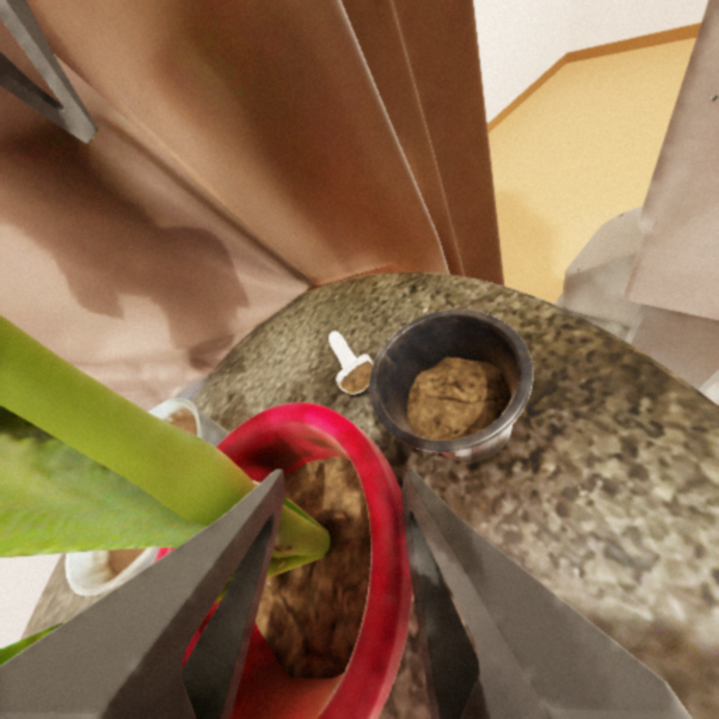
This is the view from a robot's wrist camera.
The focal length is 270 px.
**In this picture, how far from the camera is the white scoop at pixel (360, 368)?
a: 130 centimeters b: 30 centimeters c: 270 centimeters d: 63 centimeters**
b

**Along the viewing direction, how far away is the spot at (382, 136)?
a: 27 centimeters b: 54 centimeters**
a

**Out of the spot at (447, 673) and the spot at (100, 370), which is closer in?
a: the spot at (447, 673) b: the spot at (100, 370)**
a

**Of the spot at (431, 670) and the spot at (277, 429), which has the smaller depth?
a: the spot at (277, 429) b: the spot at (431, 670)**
b

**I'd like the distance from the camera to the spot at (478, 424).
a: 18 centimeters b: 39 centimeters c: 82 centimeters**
a

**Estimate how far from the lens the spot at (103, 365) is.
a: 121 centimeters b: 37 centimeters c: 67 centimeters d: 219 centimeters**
b

